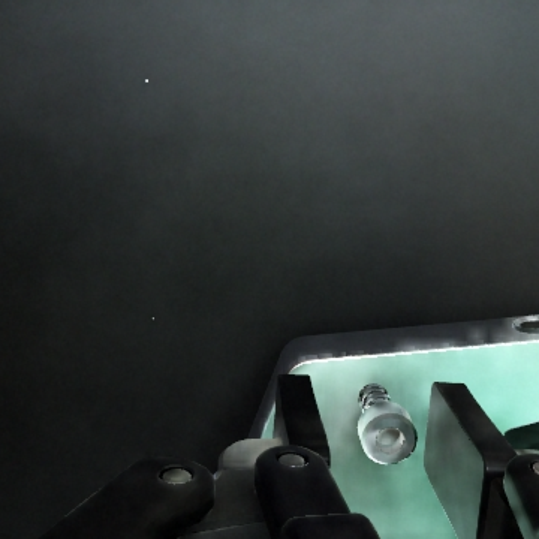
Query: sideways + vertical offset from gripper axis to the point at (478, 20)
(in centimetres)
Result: Right by 3.3 centimetres, then up by 8.8 centimetres
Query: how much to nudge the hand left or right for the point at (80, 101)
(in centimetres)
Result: Left by 6.9 centimetres
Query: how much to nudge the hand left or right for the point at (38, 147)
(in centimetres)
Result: Left by 8.1 centimetres
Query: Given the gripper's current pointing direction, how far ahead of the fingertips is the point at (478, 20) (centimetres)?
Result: 4.4 centimetres
